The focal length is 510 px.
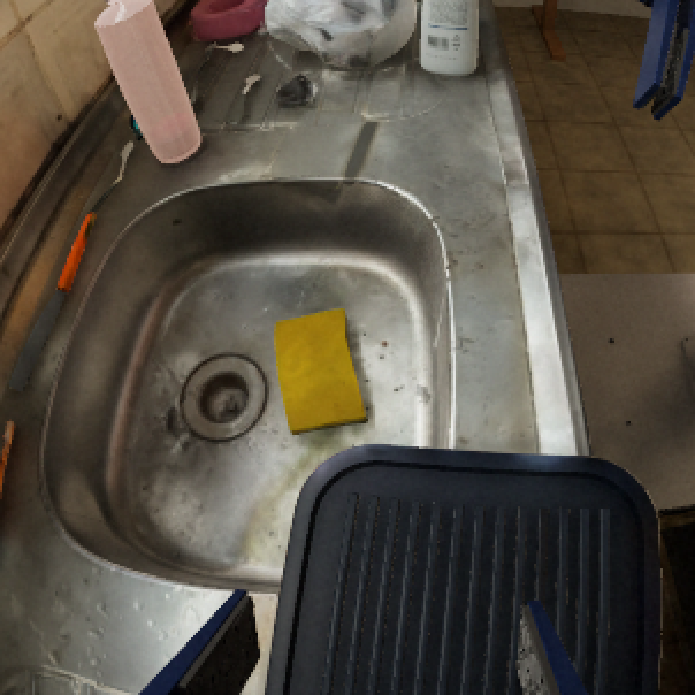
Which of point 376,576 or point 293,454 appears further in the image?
point 293,454

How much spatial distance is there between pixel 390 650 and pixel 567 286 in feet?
2.975

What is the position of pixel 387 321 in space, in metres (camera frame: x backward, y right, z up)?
(-0.504, 0.040, 0.026)

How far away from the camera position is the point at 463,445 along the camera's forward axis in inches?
12.82

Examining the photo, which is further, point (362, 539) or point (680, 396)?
point (680, 396)

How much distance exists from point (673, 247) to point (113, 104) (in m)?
1.604

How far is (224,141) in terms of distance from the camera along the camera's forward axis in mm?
528

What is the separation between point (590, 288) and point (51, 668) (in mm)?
1062

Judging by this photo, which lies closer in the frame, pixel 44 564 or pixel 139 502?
pixel 44 564

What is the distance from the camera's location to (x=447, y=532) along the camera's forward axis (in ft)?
0.886

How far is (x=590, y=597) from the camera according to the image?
0.234 meters

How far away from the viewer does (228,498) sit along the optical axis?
44.0cm

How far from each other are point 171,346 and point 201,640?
17.43 inches

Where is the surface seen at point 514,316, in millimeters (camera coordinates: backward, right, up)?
(-366, 124, 22)

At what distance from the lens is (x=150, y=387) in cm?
50.6

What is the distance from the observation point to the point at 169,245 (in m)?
0.530

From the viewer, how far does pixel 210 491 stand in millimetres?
446
